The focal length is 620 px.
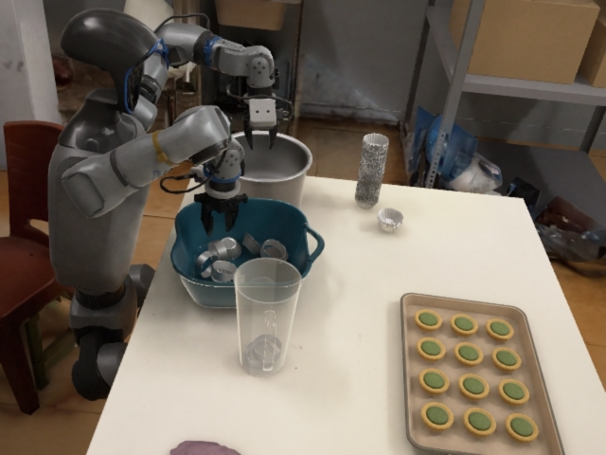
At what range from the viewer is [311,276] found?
1.201 m

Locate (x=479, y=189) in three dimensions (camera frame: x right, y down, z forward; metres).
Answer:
(0.713, -0.155, 2.505)

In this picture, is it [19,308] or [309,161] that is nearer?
[309,161]

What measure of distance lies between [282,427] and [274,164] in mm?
687

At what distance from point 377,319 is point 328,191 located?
423 millimetres

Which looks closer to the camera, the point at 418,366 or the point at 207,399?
the point at 207,399

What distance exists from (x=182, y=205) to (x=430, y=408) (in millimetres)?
692

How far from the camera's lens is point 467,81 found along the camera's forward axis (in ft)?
7.225

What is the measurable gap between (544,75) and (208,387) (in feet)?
5.993

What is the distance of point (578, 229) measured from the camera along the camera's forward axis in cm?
245.8

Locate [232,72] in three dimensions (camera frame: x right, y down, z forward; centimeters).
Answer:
(-13.2, -29.1, 116.5)

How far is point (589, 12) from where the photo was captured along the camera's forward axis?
2.114 metres

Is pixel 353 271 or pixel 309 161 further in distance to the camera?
pixel 309 161

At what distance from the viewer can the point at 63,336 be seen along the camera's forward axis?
195.4 cm

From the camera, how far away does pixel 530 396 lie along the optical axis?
100.5 centimetres

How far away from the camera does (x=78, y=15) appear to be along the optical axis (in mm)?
905

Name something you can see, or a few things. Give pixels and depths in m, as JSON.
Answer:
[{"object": "pastry ring", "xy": [205, 274], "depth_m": 1.171}, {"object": "clear plastic jug", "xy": [264, 313], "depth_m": 0.892}, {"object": "green tart", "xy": [507, 354], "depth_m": 1.052}]

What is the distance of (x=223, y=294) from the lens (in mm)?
1057
